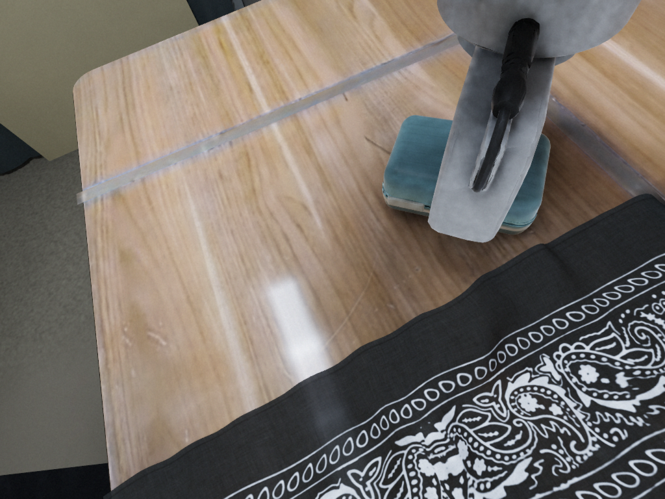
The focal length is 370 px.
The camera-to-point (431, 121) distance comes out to 302 mm.
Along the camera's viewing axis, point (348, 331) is 286 mm out.
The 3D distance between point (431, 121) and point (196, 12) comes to 1619 mm.
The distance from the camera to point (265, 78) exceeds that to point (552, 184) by 118 mm.
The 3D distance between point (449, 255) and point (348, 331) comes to 103 mm.
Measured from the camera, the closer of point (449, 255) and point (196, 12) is point (449, 255).
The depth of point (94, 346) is 1281 mm.
